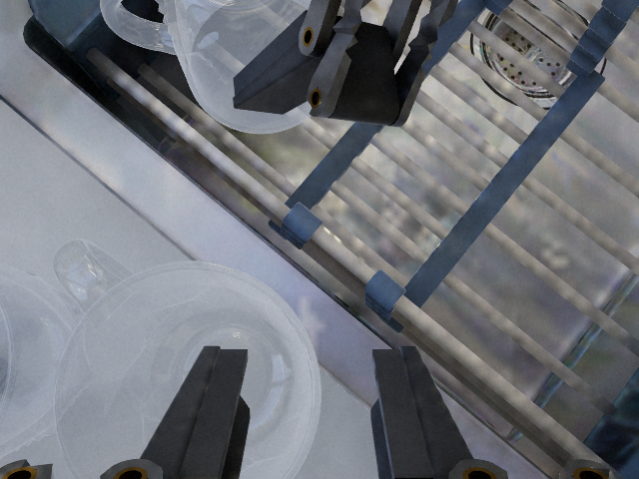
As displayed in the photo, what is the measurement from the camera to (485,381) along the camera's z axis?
273mm

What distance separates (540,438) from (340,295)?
192mm

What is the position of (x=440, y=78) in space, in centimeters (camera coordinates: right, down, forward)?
(7.0, -9.3, 36.5)

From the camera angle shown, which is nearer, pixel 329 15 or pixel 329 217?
pixel 329 15

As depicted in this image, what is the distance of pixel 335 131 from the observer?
49.0cm

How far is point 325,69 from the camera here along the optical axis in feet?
0.609

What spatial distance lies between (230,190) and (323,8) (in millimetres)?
301

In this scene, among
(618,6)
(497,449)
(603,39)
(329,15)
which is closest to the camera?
(329,15)

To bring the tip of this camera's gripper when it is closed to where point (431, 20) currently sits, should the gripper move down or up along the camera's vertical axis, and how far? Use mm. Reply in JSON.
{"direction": "up", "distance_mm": 106}

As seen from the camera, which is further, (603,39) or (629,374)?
(629,374)

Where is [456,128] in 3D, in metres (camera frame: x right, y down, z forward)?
(0.078, -0.063, 0.360)

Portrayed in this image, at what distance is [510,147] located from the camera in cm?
49.4

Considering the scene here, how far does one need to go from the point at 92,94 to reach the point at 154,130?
9.7 centimetres

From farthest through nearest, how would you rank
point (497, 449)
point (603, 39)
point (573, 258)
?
point (573, 258) > point (603, 39) > point (497, 449)

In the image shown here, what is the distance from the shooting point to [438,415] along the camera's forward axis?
140mm

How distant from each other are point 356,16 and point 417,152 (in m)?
0.320

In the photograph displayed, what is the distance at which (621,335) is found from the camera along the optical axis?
0.341m

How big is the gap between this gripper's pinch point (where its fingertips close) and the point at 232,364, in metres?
0.024

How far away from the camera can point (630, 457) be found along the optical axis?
0.289 meters

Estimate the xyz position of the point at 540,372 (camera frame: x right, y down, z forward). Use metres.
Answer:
(0.159, 0.096, 0.456)

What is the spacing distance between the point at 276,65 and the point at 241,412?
0.383 feet

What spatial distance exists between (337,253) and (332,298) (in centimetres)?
2.3

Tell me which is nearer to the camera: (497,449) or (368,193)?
(497,449)

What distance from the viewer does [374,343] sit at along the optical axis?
26.4 centimetres

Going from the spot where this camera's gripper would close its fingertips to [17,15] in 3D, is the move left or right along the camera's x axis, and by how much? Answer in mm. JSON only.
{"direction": "left", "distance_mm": 134}

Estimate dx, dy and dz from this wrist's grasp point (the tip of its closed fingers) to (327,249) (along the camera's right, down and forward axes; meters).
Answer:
(0.006, -0.035, 0.106)

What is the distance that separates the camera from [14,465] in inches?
4.58
